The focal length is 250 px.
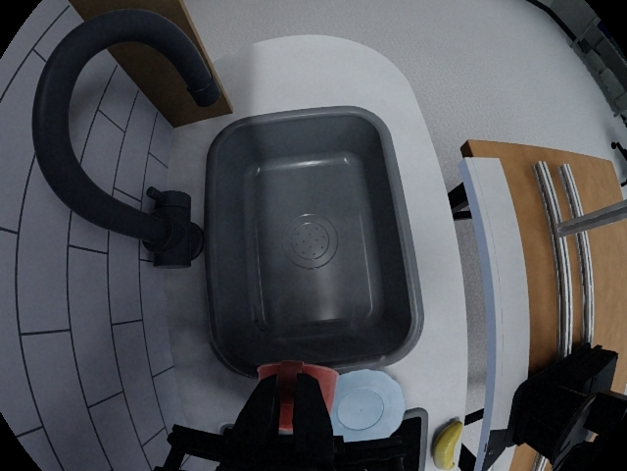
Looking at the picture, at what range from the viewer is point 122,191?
5.95 inches

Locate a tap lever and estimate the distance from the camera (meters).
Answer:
(162, 201), 0.166 meters

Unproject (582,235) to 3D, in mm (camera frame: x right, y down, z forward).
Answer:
(422, -1, 223)

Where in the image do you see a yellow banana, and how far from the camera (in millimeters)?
(443,451), 143 millimeters

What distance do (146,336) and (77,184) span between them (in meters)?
0.14

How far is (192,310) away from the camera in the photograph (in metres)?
0.20

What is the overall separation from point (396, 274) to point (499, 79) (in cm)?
148.6

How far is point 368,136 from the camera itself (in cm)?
23.7

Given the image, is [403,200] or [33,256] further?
[403,200]

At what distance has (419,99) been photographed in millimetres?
869

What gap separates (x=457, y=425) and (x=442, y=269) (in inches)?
6.11

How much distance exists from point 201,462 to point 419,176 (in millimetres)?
369

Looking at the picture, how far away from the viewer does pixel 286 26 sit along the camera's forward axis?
988 millimetres

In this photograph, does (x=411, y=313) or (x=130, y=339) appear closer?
(x=130, y=339)

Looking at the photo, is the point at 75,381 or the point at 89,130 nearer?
the point at 75,381

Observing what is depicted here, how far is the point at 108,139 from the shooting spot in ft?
0.43

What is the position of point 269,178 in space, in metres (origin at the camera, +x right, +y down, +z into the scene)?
(-0.051, -0.067, 0.281)

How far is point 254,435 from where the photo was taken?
0.07m

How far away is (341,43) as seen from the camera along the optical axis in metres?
0.25
